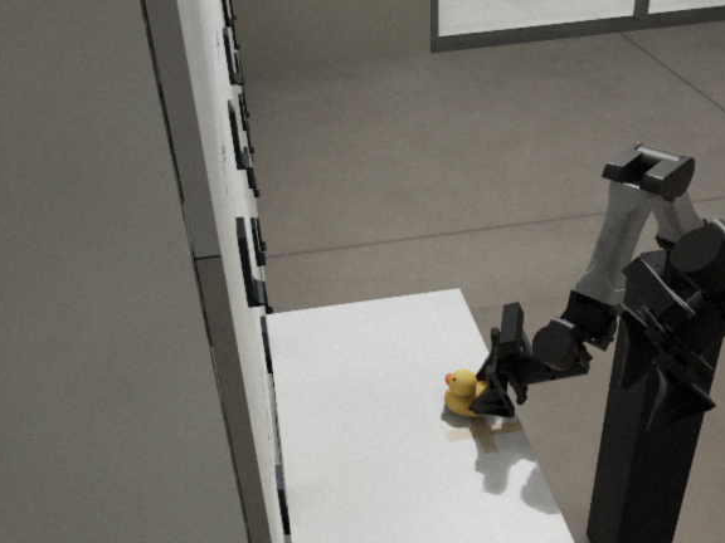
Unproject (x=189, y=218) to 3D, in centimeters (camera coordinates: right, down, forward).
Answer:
(-12.7, -3.9, 60.4)

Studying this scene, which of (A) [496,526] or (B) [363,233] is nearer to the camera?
(A) [496,526]

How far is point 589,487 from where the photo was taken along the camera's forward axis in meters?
2.21

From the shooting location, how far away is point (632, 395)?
1688 millimetres

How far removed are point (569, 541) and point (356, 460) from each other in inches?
13.51

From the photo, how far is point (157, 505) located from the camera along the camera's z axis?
764 millimetres

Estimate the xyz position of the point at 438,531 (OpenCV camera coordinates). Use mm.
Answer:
(110, 376, 1194)

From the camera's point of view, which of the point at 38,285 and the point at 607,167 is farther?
the point at 607,167

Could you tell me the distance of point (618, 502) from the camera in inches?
72.42

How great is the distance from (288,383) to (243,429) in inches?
29.47

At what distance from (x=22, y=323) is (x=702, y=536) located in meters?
1.91

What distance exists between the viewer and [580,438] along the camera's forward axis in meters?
2.36

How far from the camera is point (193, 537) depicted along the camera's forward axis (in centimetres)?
79.5

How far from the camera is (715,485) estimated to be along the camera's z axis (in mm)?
2193

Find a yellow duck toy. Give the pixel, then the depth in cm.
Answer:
[458,389], 136.0 cm

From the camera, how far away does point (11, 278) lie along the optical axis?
1.995 feet

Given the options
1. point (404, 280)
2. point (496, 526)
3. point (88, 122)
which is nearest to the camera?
point (88, 122)

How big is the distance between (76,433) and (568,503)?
5.669 feet
